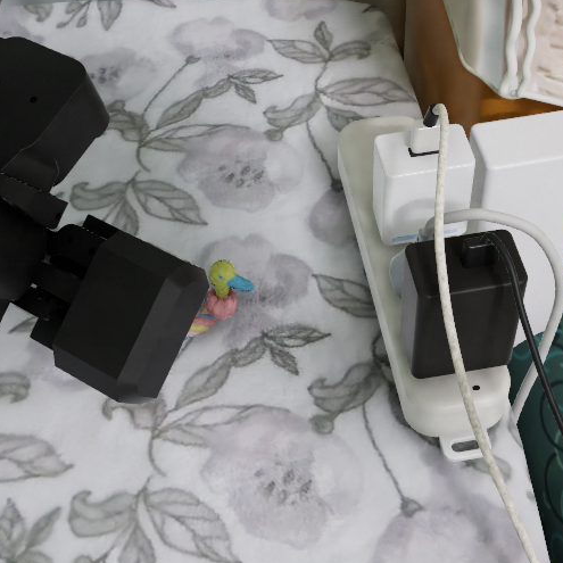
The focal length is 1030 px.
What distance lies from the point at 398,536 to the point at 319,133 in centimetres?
26.0

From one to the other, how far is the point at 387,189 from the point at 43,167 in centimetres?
16.9

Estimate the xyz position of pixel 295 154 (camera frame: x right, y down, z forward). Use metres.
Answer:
(0.008, -0.076, 0.612)

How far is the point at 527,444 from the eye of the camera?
0.592 meters

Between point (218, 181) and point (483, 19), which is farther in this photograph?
point (218, 181)

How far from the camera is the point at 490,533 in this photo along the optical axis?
461mm

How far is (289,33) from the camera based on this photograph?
2.226 feet

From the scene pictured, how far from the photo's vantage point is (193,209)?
1.933 ft

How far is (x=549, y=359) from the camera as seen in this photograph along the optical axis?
1.957 feet

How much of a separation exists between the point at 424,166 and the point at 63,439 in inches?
8.59

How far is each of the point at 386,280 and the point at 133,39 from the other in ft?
0.903

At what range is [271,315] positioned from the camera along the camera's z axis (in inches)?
21.29

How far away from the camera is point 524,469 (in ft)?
1.581

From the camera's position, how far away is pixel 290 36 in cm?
67.7

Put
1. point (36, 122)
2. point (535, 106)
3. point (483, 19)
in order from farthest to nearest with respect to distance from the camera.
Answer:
1. point (535, 106)
2. point (483, 19)
3. point (36, 122)

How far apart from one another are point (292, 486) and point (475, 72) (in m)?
0.225

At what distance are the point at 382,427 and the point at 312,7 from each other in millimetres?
320

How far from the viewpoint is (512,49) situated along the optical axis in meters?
0.484

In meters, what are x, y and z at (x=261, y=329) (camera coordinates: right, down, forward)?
(-0.011, 0.025, 0.536)

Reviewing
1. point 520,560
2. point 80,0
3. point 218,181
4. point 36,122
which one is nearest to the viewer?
point 36,122

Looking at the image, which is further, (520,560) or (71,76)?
(520,560)

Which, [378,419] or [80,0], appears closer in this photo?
[378,419]

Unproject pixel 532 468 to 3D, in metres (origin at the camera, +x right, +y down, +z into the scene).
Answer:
(0.143, 0.106, 0.586)
